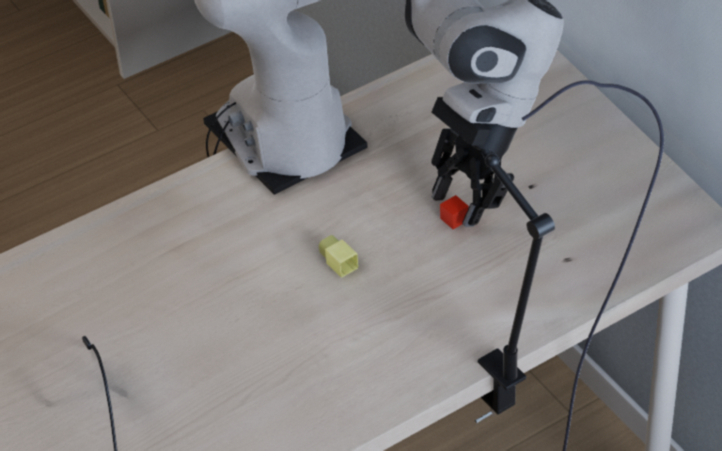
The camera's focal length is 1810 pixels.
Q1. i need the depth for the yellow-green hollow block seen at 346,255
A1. 2.56 m

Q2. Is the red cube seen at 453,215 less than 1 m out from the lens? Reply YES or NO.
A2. NO

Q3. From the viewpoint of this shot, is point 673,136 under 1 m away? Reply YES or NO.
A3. NO

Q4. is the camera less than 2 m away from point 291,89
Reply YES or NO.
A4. NO

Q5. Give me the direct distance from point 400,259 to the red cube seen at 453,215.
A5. 0.10 m

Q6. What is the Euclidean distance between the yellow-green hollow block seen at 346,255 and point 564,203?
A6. 0.34 m

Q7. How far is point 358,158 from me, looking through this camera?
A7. 2.75 m

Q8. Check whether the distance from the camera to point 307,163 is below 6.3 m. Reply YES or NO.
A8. YES

